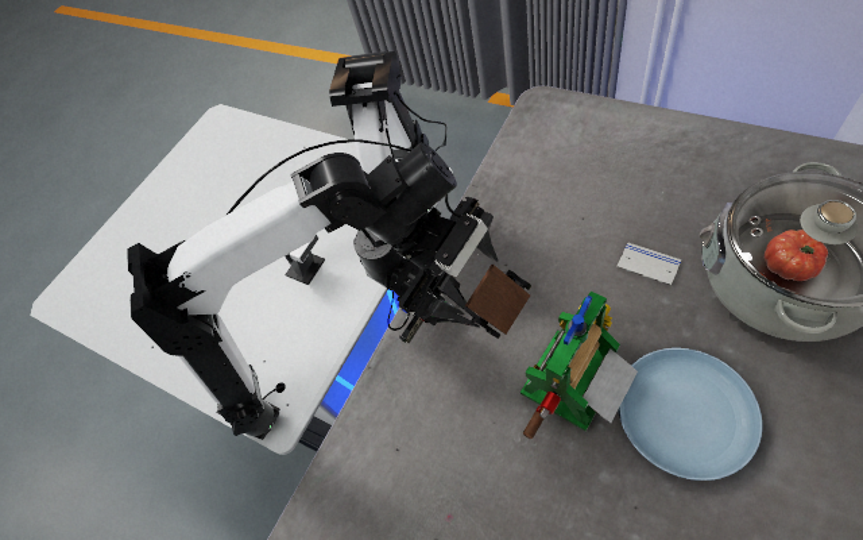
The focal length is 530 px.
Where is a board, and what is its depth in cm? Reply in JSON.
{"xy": [502, 290], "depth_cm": 73.8}
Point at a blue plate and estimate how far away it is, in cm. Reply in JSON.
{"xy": [699, 413], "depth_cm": 79.9}
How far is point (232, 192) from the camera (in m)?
1.224
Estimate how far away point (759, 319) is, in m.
0.802
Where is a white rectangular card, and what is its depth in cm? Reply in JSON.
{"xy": [639, 257], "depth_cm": 95.4}
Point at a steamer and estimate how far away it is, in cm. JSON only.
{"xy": [718, 254], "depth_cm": 81.8}
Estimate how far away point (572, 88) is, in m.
2.035
